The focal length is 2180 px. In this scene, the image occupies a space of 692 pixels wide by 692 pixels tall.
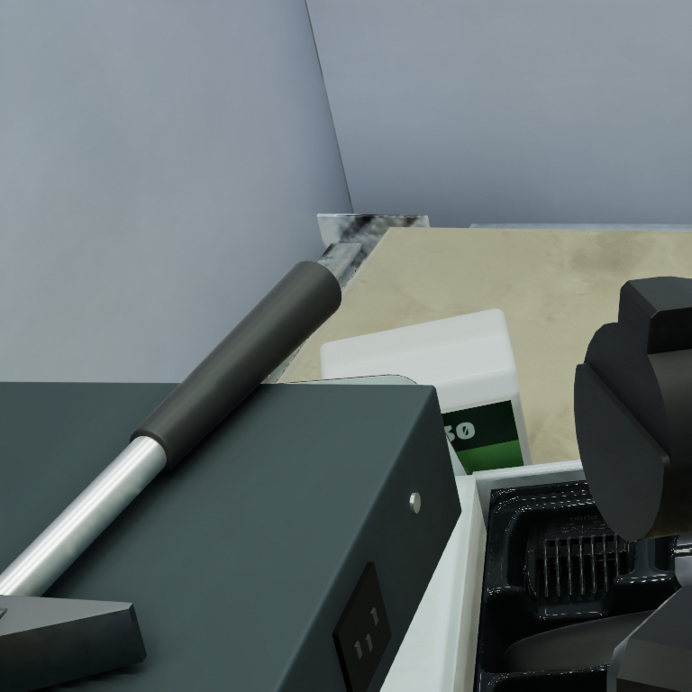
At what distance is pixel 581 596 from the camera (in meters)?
0.904

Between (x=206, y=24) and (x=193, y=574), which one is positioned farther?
(x=206, y=24)

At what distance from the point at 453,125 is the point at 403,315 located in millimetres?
157

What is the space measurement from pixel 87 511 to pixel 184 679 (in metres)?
0.059

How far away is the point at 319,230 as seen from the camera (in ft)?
4.353

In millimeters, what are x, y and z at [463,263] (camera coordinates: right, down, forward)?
(67, -47, 1239)

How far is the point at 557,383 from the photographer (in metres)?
1.112

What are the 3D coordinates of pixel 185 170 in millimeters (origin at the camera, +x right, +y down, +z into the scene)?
(-86, -94, 1172)

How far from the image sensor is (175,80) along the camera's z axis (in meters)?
1.158

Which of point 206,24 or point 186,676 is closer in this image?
point 186,676

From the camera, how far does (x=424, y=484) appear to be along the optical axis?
0.545 m

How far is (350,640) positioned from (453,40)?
2.683ft

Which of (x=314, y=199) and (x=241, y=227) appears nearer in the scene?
(x=241, y=227)

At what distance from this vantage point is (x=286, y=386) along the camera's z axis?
56.5 cm

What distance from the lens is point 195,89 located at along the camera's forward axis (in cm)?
117.9

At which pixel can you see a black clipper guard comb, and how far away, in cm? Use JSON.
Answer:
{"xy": [536, 541], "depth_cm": 92.6}

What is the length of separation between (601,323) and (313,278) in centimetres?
58.9

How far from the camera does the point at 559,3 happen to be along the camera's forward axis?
1.234 meters
